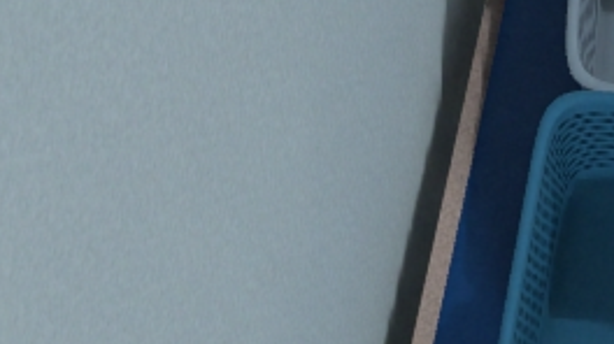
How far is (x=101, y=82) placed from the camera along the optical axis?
45.6 cm

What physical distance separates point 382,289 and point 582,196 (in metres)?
0.15

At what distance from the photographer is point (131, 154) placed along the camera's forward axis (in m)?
0.49

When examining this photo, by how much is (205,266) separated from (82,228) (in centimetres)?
12.3

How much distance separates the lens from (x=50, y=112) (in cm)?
42.5

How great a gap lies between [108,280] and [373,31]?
1.146ft

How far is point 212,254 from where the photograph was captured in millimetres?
580

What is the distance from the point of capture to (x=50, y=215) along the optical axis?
433 millimetres

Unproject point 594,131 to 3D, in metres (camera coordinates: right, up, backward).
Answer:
(0.184, 0.026, -0.826)

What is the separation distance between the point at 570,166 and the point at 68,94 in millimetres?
490

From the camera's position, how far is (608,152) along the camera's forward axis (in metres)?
0.85

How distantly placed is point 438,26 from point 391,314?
0.704 ft

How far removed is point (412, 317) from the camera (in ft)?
3.34

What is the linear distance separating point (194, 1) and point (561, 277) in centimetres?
42.7

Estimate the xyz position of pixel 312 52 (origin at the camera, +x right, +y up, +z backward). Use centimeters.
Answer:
(0.3, 6.2, -67.9)

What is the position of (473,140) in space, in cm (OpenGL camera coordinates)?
(11.8, 2.2, -92.2)

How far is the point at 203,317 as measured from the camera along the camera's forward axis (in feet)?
1.90

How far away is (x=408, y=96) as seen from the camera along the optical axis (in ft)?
2.95
